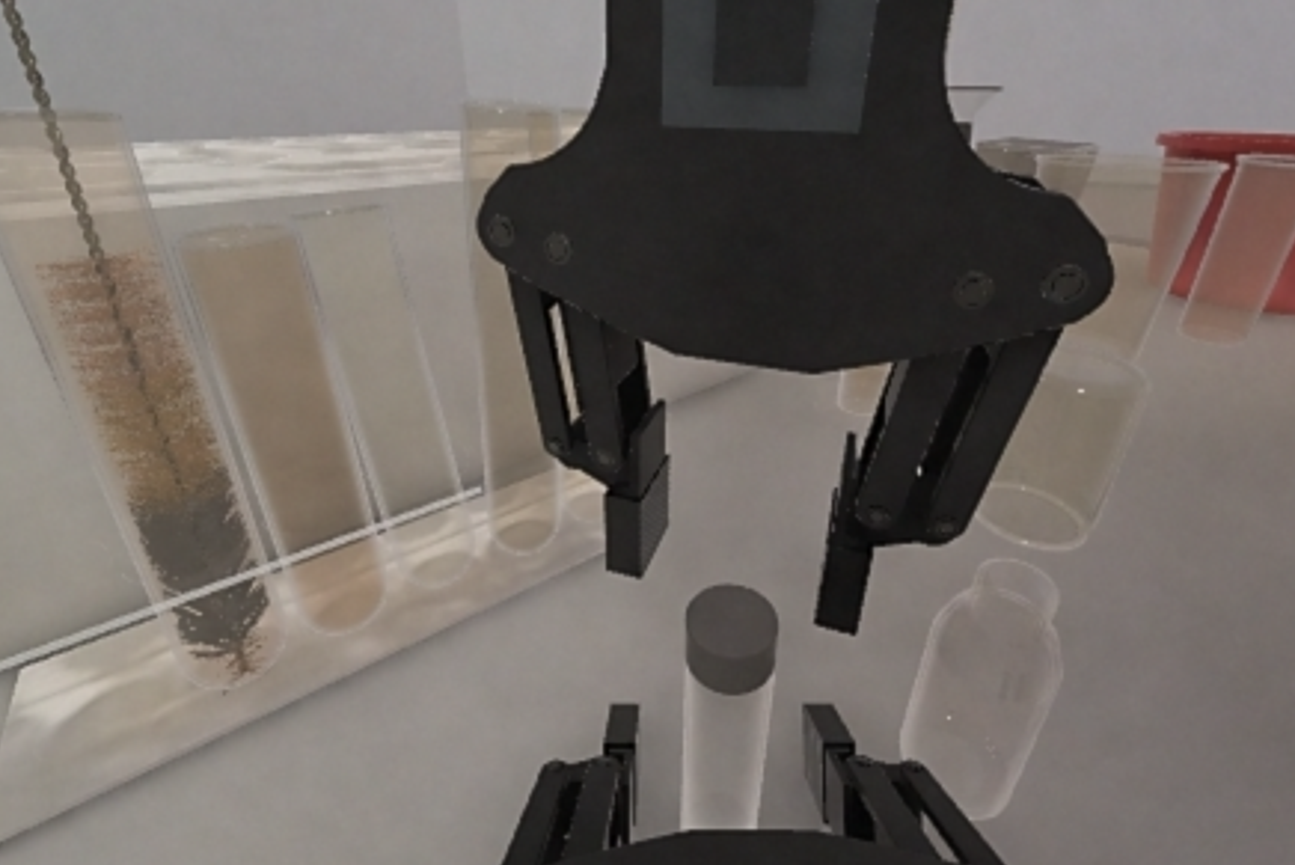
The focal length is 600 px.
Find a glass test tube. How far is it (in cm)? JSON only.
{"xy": [274, 292], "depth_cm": 16.5}
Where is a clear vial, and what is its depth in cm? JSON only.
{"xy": [729, 768], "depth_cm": 13.7}
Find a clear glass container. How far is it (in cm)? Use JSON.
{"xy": [1005, 661], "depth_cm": 14.8}
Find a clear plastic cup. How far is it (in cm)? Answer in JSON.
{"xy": [1240, 239], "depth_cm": 45.3}
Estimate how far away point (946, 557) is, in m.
0.265
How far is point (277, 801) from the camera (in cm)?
17.4
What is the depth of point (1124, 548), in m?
0.270
